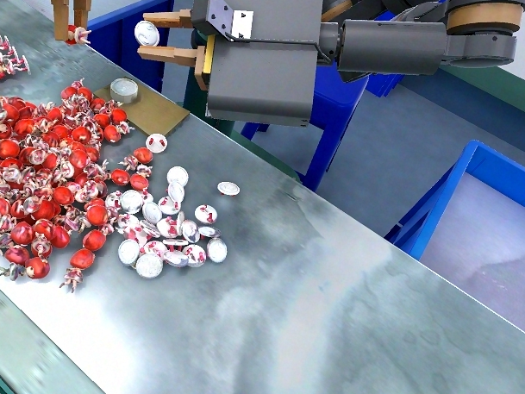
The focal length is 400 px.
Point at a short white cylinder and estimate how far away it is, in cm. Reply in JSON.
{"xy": [127, 90], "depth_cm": 52.9}
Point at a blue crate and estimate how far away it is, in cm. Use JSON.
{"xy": [473, 158], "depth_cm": 92.5}
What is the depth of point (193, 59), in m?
0.364
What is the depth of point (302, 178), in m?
1.332
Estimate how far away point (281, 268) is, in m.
0.425
